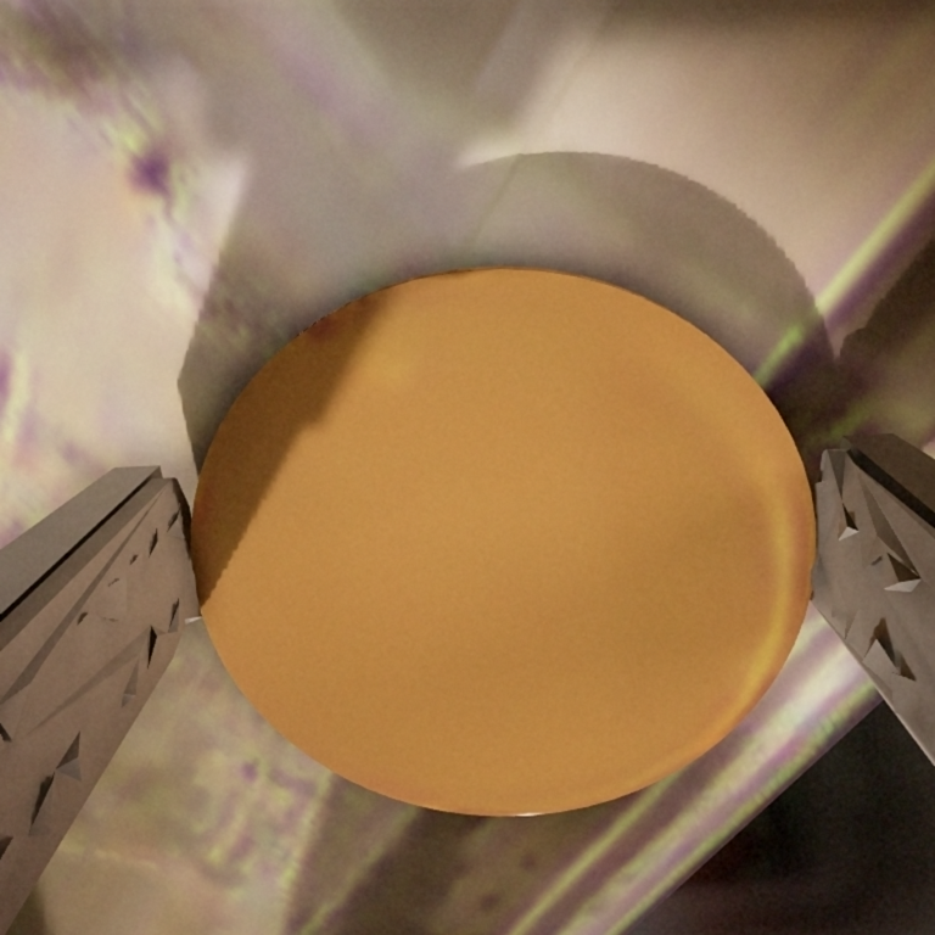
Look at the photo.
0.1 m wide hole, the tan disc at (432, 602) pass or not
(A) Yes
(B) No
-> (A)
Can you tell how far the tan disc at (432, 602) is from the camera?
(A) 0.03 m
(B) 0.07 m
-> (B)
